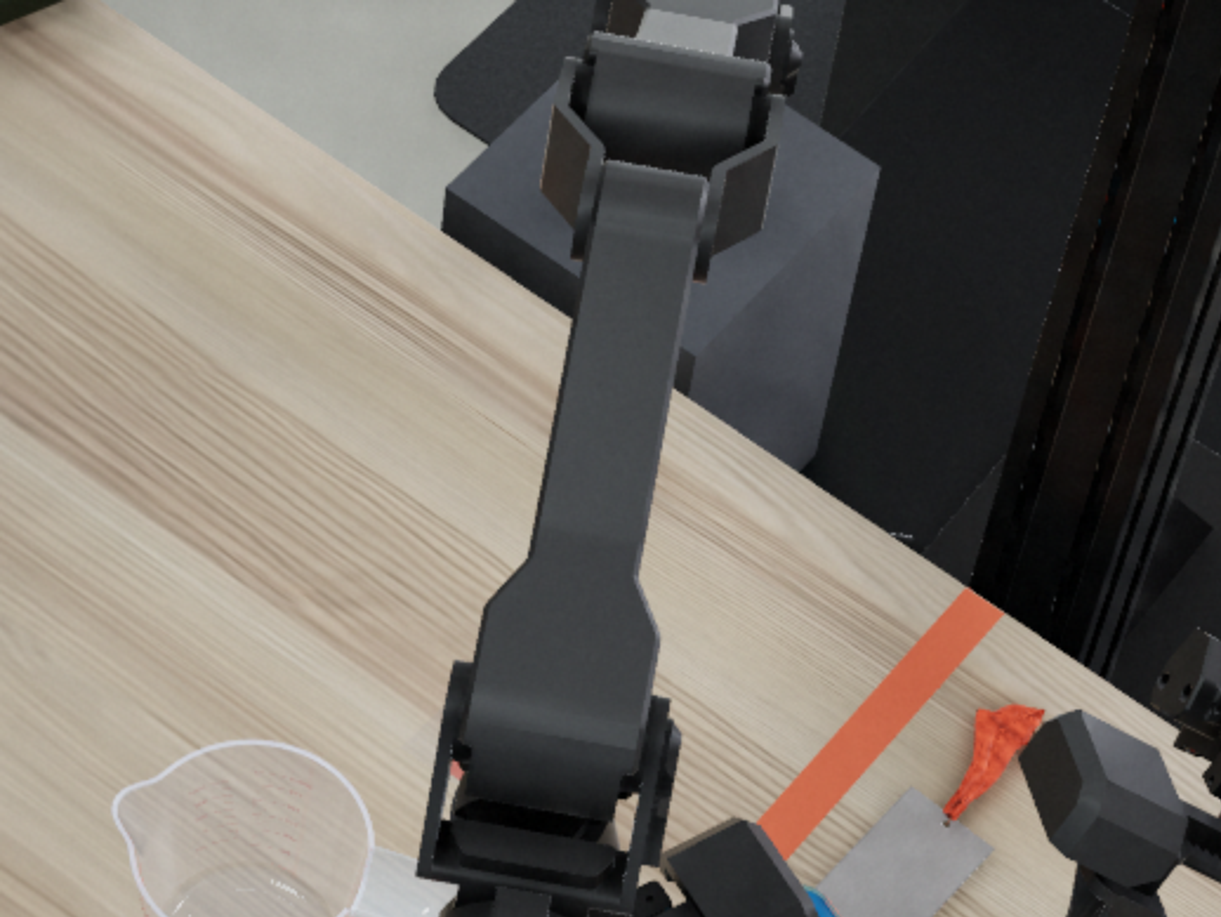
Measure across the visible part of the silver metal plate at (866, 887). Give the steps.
True span ~ 4.3 cm
Edges: (910, 787), (987, 857)
Span in the image = sqrt((987 - 910)**2 + (857 - 787)**2) = 104 px
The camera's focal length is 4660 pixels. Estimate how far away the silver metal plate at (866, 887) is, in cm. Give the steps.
Distance from the camera = focal length * true span / span in the image = 4660 * 4.3 / 104 = 192.7 cm
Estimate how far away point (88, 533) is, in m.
1.943
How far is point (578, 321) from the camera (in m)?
1.615
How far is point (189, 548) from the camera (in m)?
1.945
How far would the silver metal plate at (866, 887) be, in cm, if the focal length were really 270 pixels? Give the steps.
Distance from the camera = focal length * true span / span in the image = 270 * 4.3 / 104 = 11.2 cm
